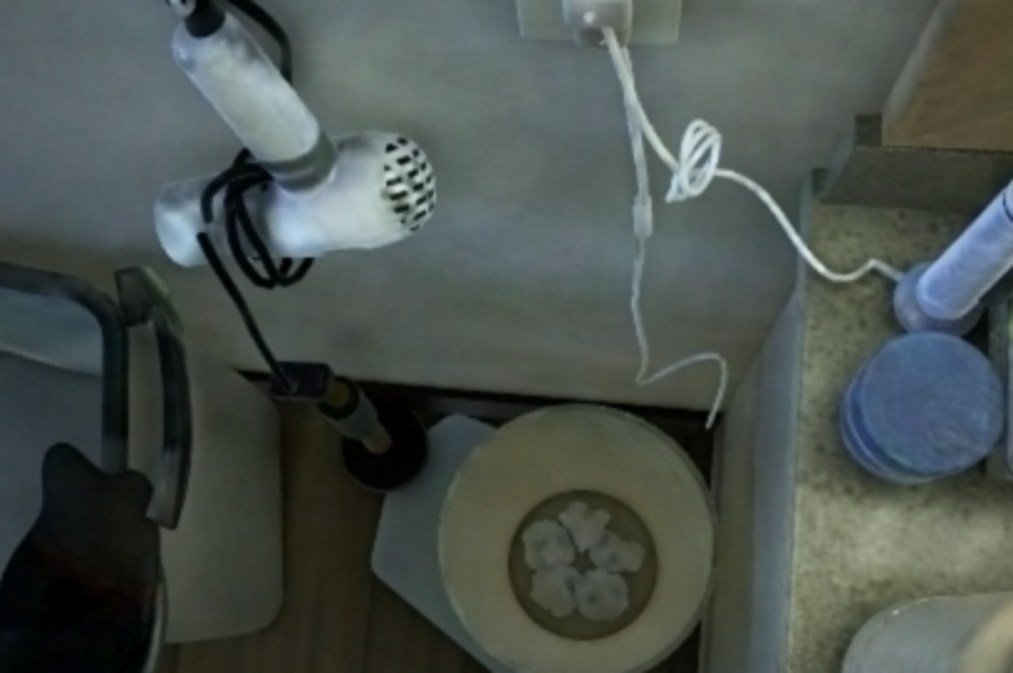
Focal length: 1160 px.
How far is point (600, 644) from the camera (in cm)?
136.0
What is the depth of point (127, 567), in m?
0.895
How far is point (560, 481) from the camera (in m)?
1.410
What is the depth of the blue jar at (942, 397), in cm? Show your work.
Physical size ≈ 8.0 cm
Edges: (847, 445), (995, 371)
Size in pixels = √((995 − 847)² + (445 − 371)²) = 165 px
Distance = focal length × physical size / size in pixels = 1160 × 8.0 / 165 = 56.2 cm
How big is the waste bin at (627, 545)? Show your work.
Physical size ≈ 26.4 cm
Edges: (478, 445), (678, 645)
Size in pixels = √((678 − 478)² + (645 − 445)²) = 283 px
